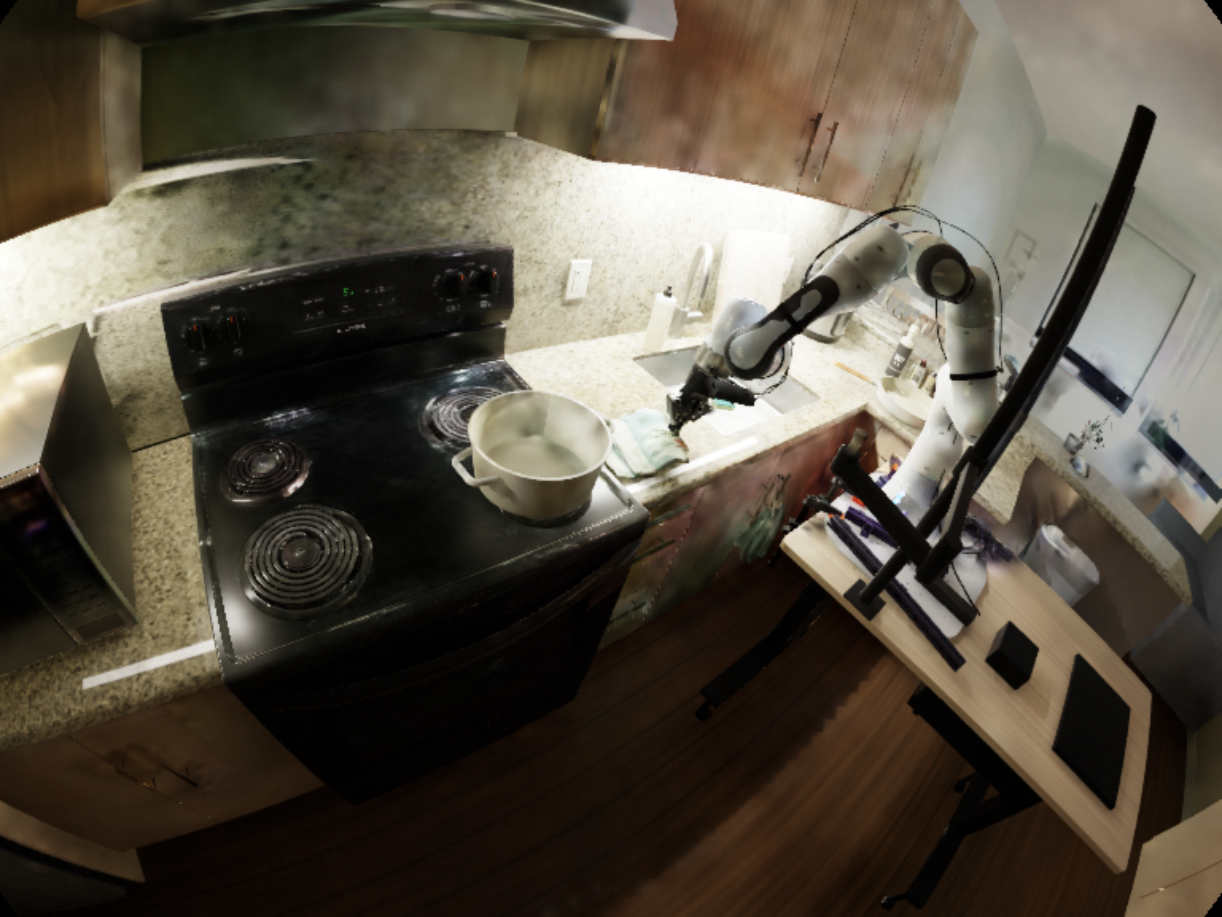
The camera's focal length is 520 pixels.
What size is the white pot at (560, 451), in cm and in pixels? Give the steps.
True span ≈ 23.8 cm
Opposite edges: (469, 421), (596, 481)
Span in pixels = sqrt((596 - 469)^2 + (481 - 421)^2) = 140 px
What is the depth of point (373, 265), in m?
0.89
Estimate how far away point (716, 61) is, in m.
0.78
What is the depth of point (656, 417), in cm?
118.8
